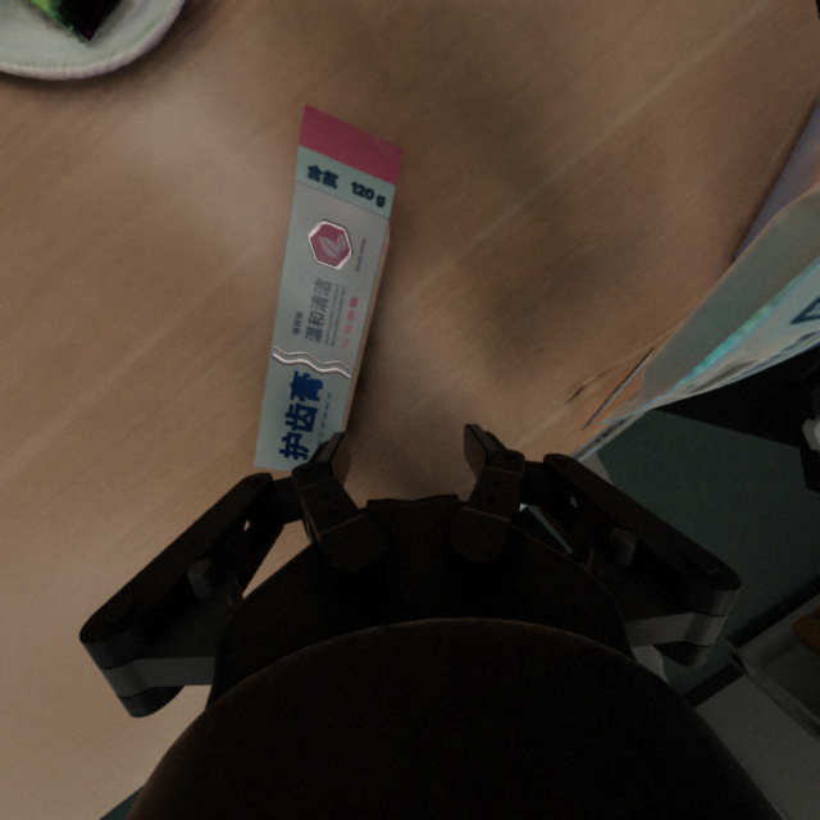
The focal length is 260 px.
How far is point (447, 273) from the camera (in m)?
0.215
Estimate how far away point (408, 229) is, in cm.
20.1
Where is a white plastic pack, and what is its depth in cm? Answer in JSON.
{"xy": [750, 310], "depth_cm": 7.7}
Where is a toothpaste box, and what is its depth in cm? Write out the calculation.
Pixel: (337, 309)
Endpoints: (279, 285), (375, 300)
Span in the image = √((375 - 279)² + (300 - 285)²) = 97 px
Physical span ≈ 6.2 cm
Distance = focal length × physical span / span in the image = 260 × 6.2 / 97 = 16.6 cm
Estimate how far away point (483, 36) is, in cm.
17.5
